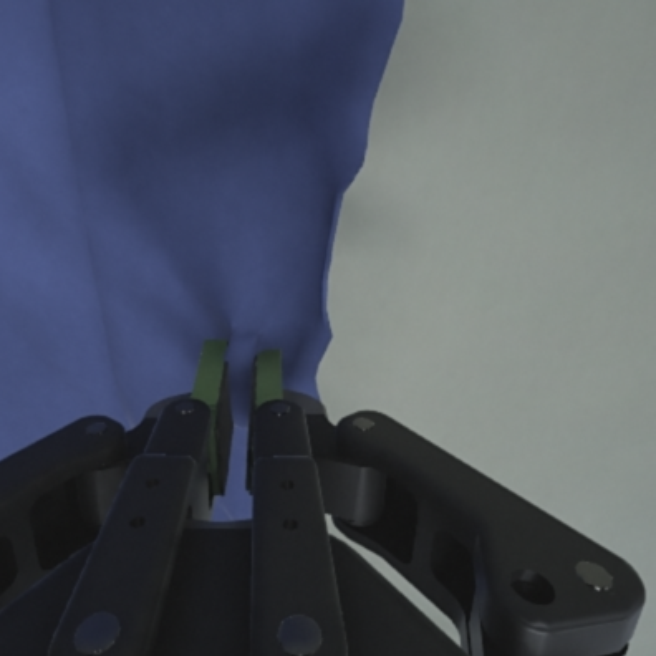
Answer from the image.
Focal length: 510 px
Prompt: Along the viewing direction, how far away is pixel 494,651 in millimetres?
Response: Estimated at 80 mm.

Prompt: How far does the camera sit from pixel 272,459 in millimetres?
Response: Close to 95 mm.

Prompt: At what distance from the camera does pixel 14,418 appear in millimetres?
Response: Approximately 266 mm.

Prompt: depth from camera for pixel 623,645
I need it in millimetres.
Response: Pixel 623,645 sits about 81 mm away.

